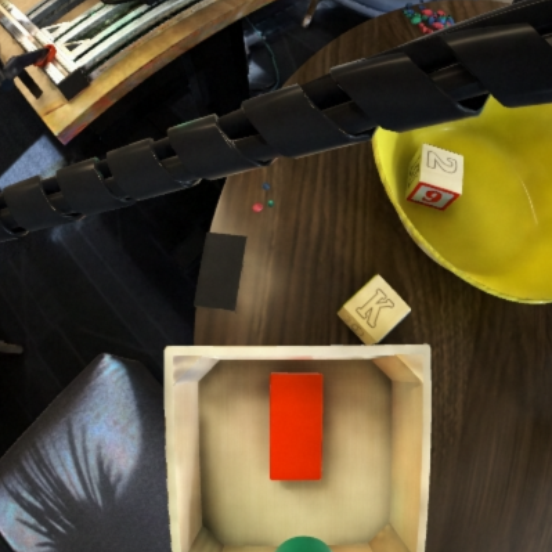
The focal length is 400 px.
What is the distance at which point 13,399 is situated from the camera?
4.092 feet

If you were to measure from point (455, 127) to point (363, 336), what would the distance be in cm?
17.9

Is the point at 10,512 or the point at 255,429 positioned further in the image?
the point at 10,512

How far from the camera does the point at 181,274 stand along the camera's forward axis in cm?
134.4

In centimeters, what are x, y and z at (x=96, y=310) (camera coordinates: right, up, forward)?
(-63.8, -10.9, 132.1)

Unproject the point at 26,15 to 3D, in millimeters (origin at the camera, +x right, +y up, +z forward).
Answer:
(-403, 446, 479)

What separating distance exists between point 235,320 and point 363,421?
0.102 metres

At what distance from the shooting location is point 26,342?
129.8 centimetres

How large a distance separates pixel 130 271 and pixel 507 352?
1.297 metres

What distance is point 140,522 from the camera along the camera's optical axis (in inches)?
30.68

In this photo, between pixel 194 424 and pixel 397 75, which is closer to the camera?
pixel 397 75

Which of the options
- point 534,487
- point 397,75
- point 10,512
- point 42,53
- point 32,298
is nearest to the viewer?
point 397,75

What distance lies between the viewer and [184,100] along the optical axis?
1.522m

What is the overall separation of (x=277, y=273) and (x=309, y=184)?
67 millimetres

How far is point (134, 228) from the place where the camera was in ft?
4.558

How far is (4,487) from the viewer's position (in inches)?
31.80

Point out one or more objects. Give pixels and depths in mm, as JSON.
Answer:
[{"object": "small wooden cube", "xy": [382, 306], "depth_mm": 223}]

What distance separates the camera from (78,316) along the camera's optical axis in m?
1.318
